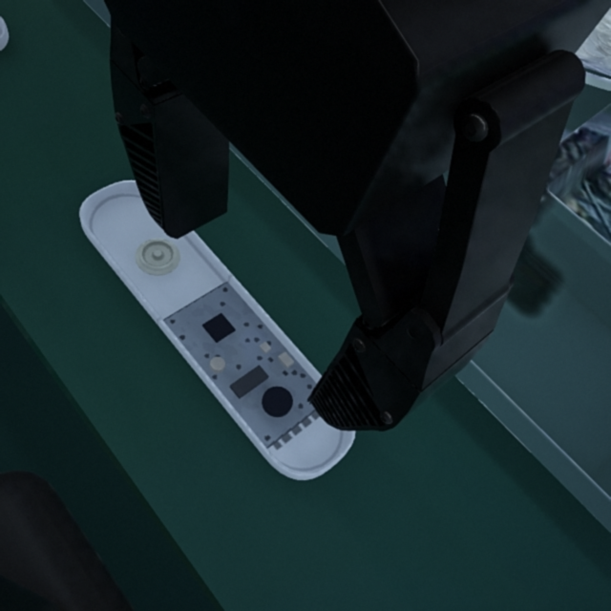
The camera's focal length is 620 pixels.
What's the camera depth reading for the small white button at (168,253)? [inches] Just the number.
10.2
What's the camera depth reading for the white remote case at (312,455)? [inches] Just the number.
9.0
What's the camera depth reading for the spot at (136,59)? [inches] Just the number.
6.4
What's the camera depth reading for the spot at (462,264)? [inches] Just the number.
4.2
